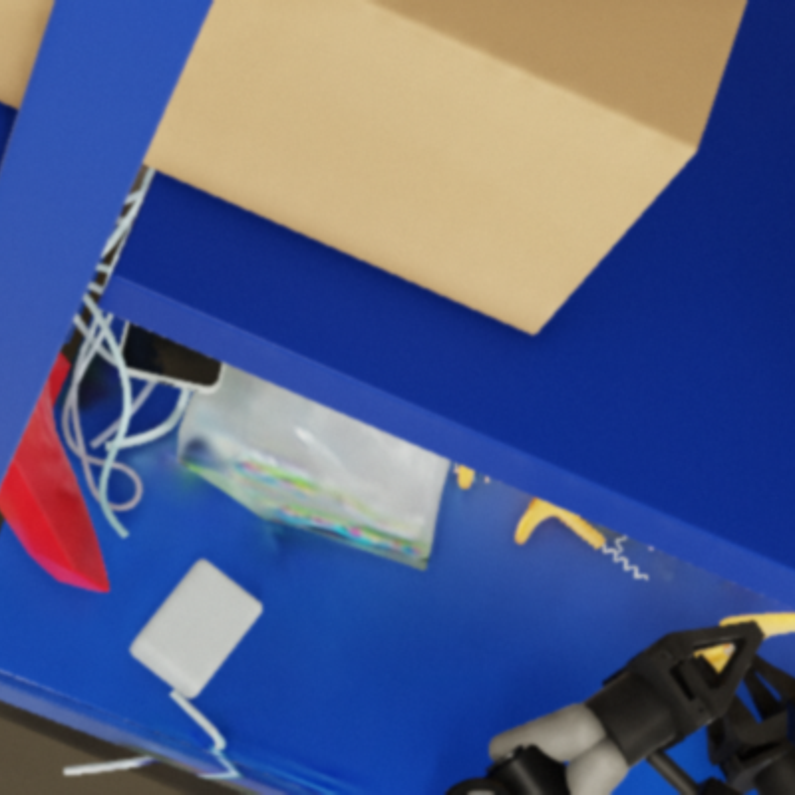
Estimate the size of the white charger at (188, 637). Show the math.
Physical span ≈ 8.6 cm
Opposite edges: (159, 676), (232, 582)
Apparent span = √((232 - 159)² + (676 - 582)²) = 119 px
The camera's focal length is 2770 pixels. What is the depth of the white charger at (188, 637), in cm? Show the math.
Depth = focal length × physical span / apparent span = 2770 × 8.6 / 119 = 200.2 cm
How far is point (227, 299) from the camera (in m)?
1.370
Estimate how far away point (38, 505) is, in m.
1.949
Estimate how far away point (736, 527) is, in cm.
139.7
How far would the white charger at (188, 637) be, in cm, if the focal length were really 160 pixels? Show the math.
Depth = focal length × physical span / apparent span = 160 × 8.6 / 119 = 11.6 cm
